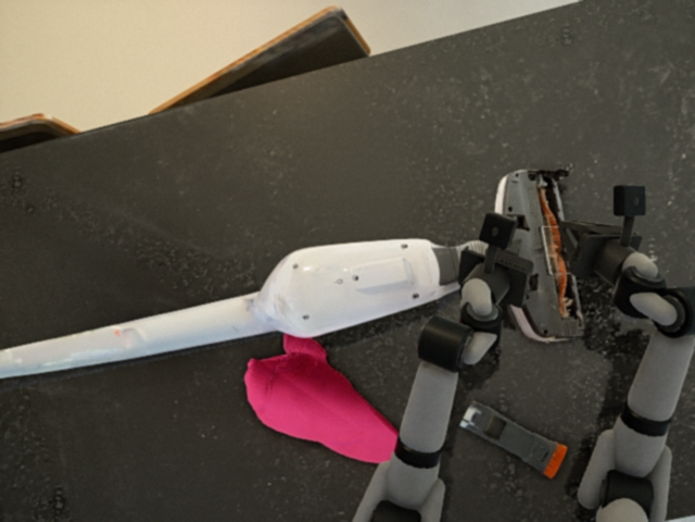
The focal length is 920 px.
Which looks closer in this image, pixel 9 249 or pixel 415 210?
pixel 415 210

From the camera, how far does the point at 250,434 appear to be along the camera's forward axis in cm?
147.9

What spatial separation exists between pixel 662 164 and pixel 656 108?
9.5 cm

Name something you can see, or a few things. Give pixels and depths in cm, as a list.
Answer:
- pink cloth [297,376]: 146.9 cm

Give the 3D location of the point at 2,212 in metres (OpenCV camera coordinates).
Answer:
(-0.607, -0.085, 1.625)

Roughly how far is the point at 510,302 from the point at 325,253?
0.945ft

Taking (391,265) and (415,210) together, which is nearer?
(391,265)

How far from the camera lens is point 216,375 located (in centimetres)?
150.7

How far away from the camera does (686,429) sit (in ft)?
4.53

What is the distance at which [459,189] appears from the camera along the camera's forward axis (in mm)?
1506

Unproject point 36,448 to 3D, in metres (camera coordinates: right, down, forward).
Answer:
(-0.515, 0.310, 1.529)

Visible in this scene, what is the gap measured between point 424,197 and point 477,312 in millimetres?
348

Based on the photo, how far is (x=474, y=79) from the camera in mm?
1540

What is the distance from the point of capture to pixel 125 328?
4.889ft

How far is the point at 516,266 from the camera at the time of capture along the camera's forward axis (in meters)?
1.29

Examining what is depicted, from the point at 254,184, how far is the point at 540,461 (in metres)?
0.65

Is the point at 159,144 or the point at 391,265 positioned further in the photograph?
the point at 159,144

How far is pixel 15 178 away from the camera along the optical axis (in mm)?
1634
